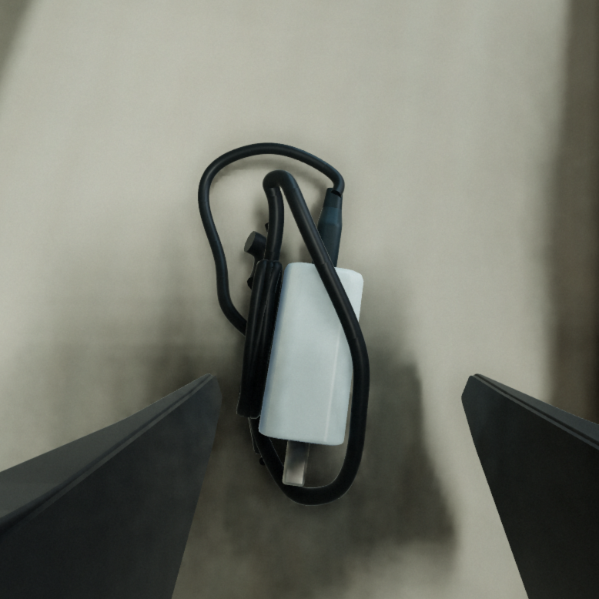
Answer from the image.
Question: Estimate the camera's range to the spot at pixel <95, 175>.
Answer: It's 0.155 meters away.

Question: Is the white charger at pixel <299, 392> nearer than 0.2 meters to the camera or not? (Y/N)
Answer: Y.

